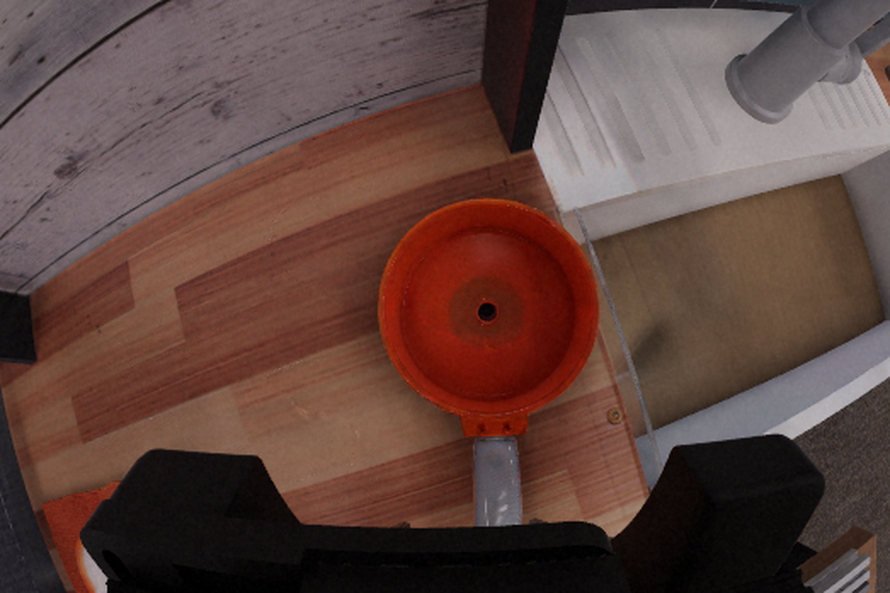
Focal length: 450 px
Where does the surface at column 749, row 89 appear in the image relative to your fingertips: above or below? Above
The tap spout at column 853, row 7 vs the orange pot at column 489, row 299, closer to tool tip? The orange pot
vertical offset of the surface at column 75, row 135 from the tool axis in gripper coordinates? Up 6.0 inches
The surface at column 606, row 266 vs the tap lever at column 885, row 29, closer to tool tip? The surface at column 606, row 266
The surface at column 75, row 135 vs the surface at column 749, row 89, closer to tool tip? The surface at column 75, row 135
